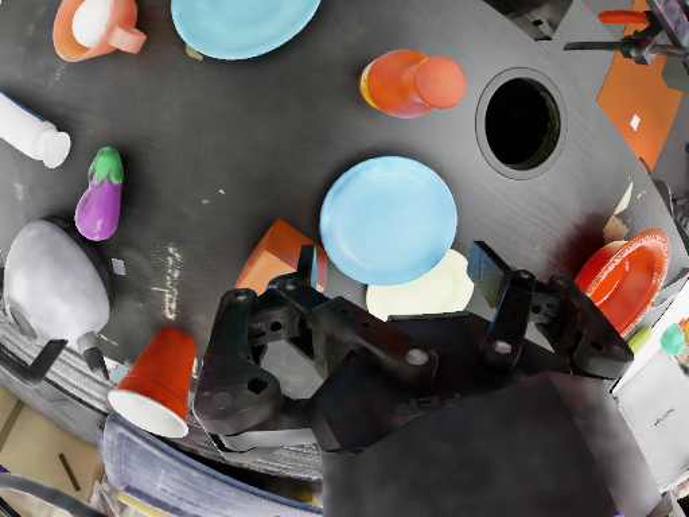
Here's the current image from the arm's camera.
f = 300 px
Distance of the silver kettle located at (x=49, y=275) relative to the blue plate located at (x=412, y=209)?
Around 30.7 cm
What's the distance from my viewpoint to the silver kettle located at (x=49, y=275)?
Around 16.5 cm
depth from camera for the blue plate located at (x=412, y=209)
Around 20.8 cm
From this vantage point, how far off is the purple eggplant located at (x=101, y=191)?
Around 16.4 cm
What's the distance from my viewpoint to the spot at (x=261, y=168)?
Around 19.5 cm
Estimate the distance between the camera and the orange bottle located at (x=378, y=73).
Around 10.5 cm
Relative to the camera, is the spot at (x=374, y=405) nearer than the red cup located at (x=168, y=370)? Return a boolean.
True
